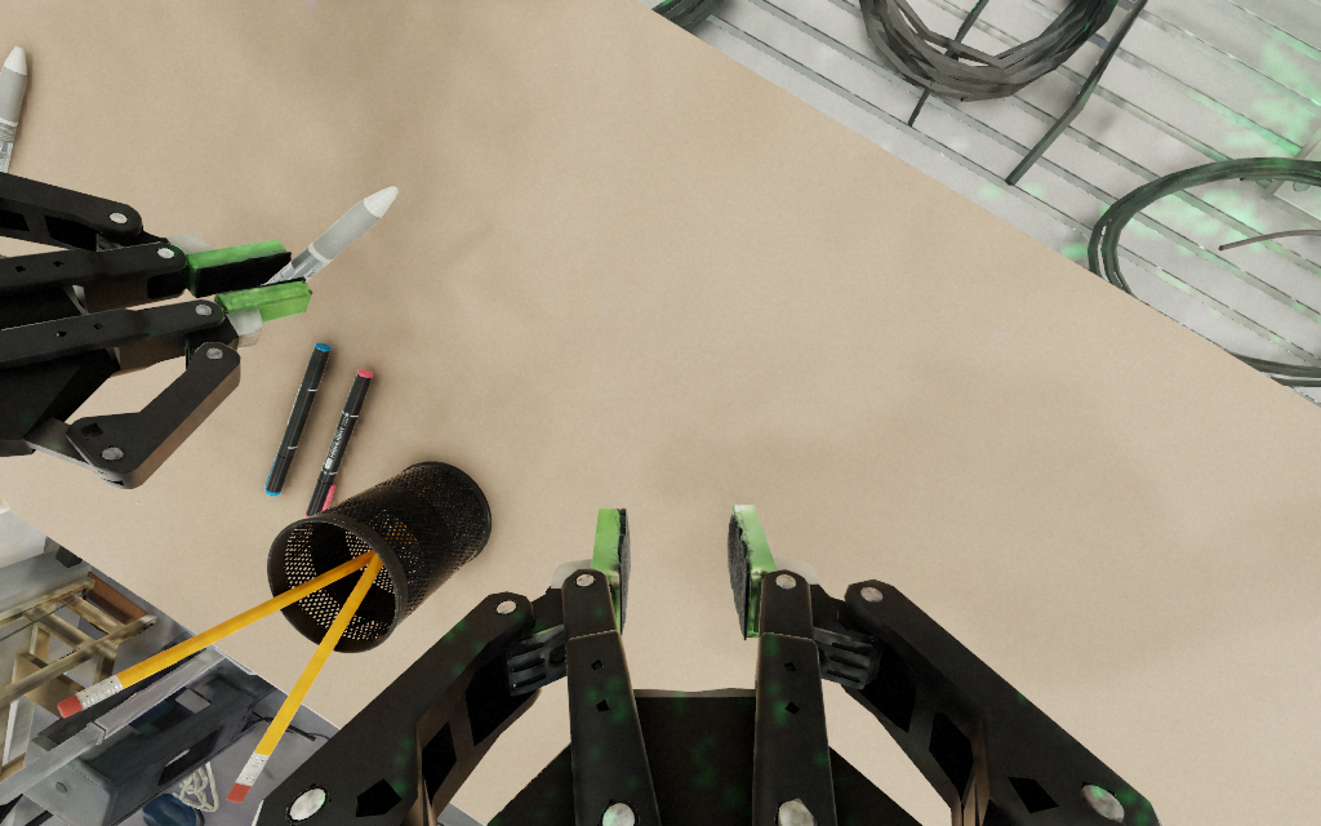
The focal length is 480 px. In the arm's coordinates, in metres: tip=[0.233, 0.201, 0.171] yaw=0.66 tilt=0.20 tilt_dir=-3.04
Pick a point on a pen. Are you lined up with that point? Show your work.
Pen: pixel (373, 212)
Where the gripper would land: (709, 428)
Offset right in the image ≈ -0.152 m
Offset up in the image ≈ 0.119 m
Image right, in the arm's axes = (cos(yaw), sin(yaw)) = (cos(0.66), sin(0.66)) = (0.790, 0.613)
Image up, in the arm's axes = (-sin(yaw), cos(yaw)) = (-0.613, 0.790)
Move = offset right × image right + offset up × image up = -0.152 × (0.790, 0.613) + 0.119 × (-0.613, 0.790) = (-0.193, 0.001) m
Goal = tip + move = (0.233, 0.201) + (-0.193, 0.001) = (0.040, 0.202) m
Length of the move = √((-0.193)² + 0.001²) = 0.193 m
Lined up (within 0.02 m)? 0.193 ≥ 0.02, so no
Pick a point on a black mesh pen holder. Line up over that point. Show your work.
Black mesh pen holder: pixel (449, 540)
Where the gripper would land: (709, 428)
Offset right in the image ≈ -0.158 m
Offset up in the image ≈ -0.068 m
Image right, in the arm's axes = (cos(yaw), sin(yaw)) = (cos(0.66), sin(0.66)) = (0.790, 0.613)
Image up, in the arm's axes = (-sin(yaw), cos(yaw)) = (-0.613, 0.790)
Move = offset right × image right + offset up × image up = -0.158 × (0.790, 0.613) + (-0.068) × (-0.613, 0.790) = (-0.083, -0.151) m
Goal = tip + move = (0.233, 0.201) + (-0.083, -0.151) = (0.150, 0.050) m
Length of the move = √((-0.083)² + (-0.151)²) = 0.172 m
Lined up before the move (within 0.02 m)? 0.172 ≥ 0.02, so no
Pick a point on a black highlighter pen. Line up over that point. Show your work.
Black highlighter pen: pixel (348, 422)
Where the gripper would land: (709, 428)
Offset right in the image ≈ -0.256 m
Offset up in the image ≈ -0.005 m
Image right, in the arm's axes = (cos(yaw), sin(yaw)) = (cos(0.66), sin(0.66)) = (0.790, 0.613)
Image up, in the arm's axes = (-sin(yaw), cos(yaw)) = (-0.613, 0.790)
Move = offset right × image right + offset up × image up = -0.256 × (0.790, 0.613) + (-0.005) × (-0.613, 0.790) = (-0.199, -0.161) m
Goal = tip + move = (0.233, 0.201) + (-0.199, -0.161) = (0.034, 0.040) m
Length of the move = √((-0.199)² + (-0.161)²) = 0.256 m
Lined up before the move (within 0.02 m)? 0.256 ≥ 0.02, so no
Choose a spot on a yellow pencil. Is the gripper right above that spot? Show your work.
Yellow pencil: pixel (262, 756)
Where the gripper would land: (709, 428)
Offset right in the image ≈ -0.201 m
Offset up in the image ≈ -0.137 m
Image right, in the arm's axes = (cos(yaw), sin(yaw)) = (cos(0.66), sin(0.66)) = (0.790, 0.613)
Image up, in the arm's axes = (-sin(yaw), cos(yaw)) = (-0.613, 0.790)
Move = offset right × image right + offset up × image up = -0.201 × (0.790, 0.613) + (-0.137) × (-0.613, 0.790) = (-0.075, -0.231) m
Goal = tip + move = (0.233, 0.201) + (-0.075, -0.231) = (0.158, -0.030) m
Length of the move = √((-0.075)² + (-0.231)²) = 0.243 m
Lined up (within 0.02 m)? 0.243 ≥ 0.02, so no
